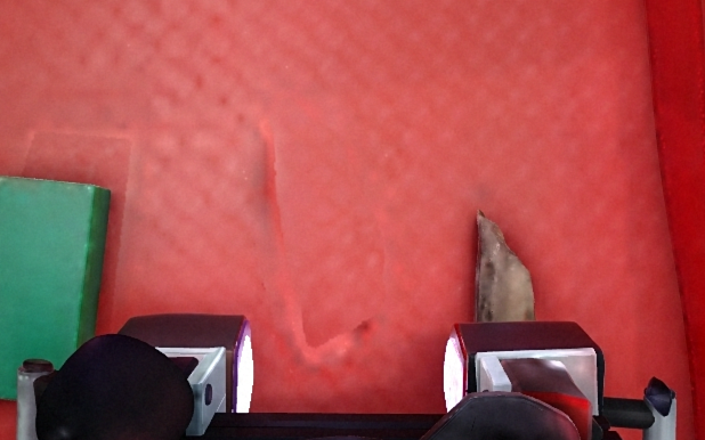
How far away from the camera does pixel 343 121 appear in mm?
208

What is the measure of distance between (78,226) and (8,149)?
38 millimetres

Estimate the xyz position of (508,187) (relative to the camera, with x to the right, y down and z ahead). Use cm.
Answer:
(4.7, -1.0, 20.8)

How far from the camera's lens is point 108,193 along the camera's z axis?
0.669 ft

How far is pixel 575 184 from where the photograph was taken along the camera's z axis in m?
0.208

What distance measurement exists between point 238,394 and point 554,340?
67 mm

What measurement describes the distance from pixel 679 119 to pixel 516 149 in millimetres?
47

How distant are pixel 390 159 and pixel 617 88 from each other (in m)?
0.072

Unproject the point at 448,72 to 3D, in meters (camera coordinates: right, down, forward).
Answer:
(0.029, -0.045, 0.209)

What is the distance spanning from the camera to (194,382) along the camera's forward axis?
120 millimetres

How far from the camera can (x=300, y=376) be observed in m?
0.206

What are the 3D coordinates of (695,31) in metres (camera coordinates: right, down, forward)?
(0.098, -0.054, 0.197)

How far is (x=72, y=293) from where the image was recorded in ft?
0.629

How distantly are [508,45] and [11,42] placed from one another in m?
0.149

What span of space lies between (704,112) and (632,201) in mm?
32

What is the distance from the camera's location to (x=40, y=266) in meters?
0.192

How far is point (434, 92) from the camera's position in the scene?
8.21 inches

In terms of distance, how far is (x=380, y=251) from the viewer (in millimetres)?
207
